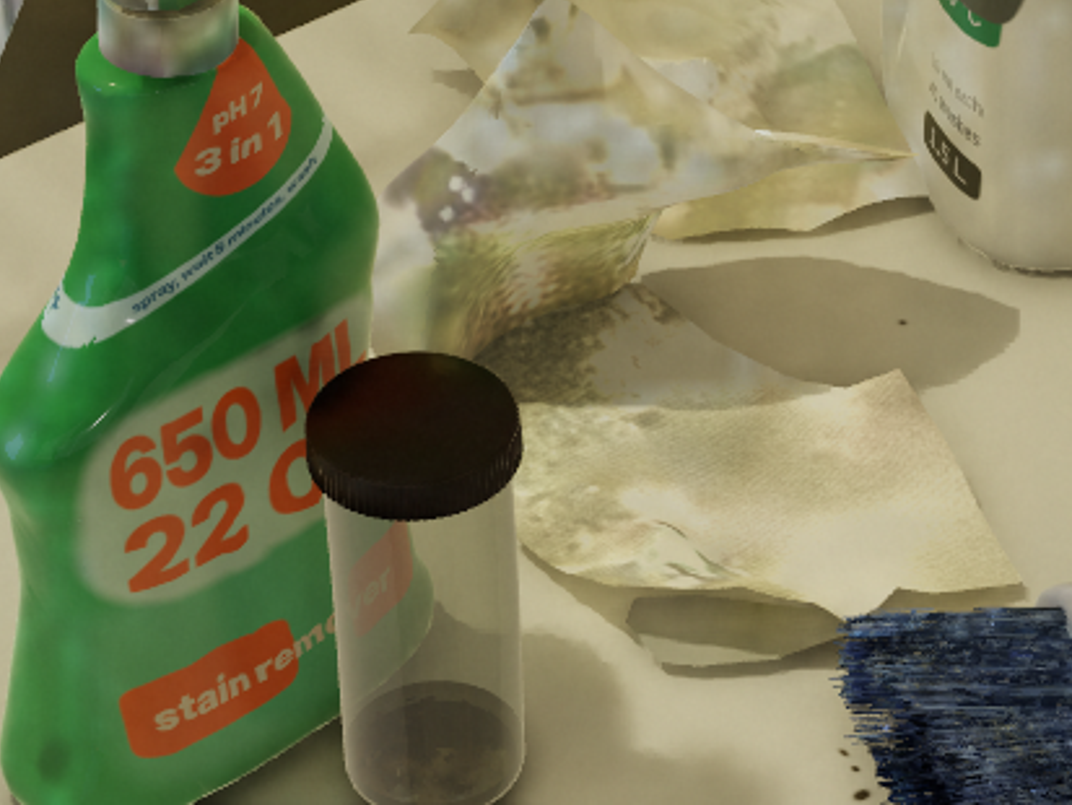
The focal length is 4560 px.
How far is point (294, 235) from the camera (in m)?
1.051
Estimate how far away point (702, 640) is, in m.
1.142
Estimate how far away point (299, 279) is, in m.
1.054
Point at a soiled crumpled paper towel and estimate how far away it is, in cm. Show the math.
Pixel: (821, 476)
Edge pixels: (586, 13), (745, 661)
Apparent span = √((745 - 586)² + (661 - 13)²) = 667 px
Actual span ≈ 17.1 cm
Depth = focal length · actual span / apparent span = 4560 · 17.1 / 667 = 116.9 cm
